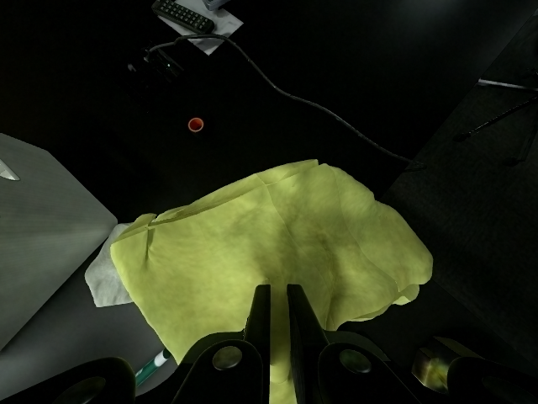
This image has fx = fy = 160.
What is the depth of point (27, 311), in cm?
29.0
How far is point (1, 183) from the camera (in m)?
0.210
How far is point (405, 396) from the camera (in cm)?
2.1
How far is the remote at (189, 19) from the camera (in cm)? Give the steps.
Actual size ≈ 16.9 cm
Edge pixels: (154, 2), (212, 31)
Apparent size = √((212 - 154)² + (31 - 2)²) = 65 px
Distance = focal length · actual size / apparent size = 160 · 16.9 / 65 = 41.6 cm
